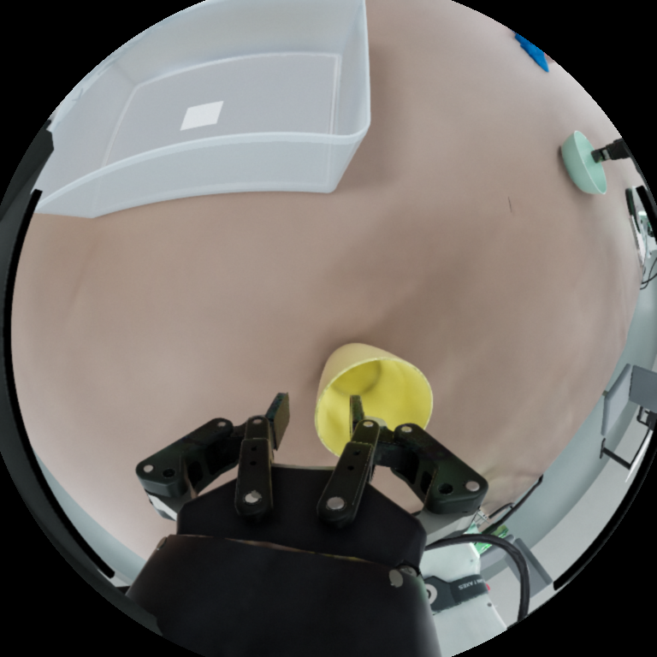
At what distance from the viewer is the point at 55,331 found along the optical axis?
0.620ft

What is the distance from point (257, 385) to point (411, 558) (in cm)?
20.1

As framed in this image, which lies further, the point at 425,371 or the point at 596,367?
the point at 596,367

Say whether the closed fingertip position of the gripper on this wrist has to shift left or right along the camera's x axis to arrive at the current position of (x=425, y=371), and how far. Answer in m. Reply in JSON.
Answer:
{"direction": "right", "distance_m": 0.105}

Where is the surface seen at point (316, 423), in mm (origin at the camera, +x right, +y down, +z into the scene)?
(-7, 57, 137)

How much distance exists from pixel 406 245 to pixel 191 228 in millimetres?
206

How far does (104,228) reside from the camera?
7.04 inches

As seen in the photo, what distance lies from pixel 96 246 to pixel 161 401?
20.4cm

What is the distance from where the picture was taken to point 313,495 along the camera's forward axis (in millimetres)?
70

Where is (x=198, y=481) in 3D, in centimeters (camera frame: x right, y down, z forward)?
(-6.2, 7.2, 8.7)

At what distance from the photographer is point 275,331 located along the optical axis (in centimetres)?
21.4

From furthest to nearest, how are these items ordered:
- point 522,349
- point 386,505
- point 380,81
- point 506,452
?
1. point 506,452
2. point 522,349
3. point 380,81
4. point 386,505

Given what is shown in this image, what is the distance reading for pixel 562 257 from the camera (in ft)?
0.74

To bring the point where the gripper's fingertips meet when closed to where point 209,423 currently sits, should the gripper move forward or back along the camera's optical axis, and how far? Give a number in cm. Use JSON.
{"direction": "back", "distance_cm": 5.4}

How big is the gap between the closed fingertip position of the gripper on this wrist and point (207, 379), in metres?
0.13

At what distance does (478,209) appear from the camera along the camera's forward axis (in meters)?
0.21

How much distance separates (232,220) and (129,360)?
19.3 centimetres

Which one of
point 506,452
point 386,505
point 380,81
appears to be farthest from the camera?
point 506,452

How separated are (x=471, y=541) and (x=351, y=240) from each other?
0.23m

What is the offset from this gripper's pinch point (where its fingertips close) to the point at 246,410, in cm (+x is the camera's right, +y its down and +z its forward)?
(-7.7, 2.7, 6.3)

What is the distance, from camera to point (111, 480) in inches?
9.23

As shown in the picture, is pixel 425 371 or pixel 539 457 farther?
pixel 539 457

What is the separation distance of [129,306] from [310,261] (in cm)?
20.1

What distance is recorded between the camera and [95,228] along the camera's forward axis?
17.7 centimetres

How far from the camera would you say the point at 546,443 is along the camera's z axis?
0.929 feet

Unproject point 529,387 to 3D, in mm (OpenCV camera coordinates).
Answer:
(284, 83, 252)

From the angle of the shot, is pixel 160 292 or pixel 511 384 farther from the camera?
pixel 511 384
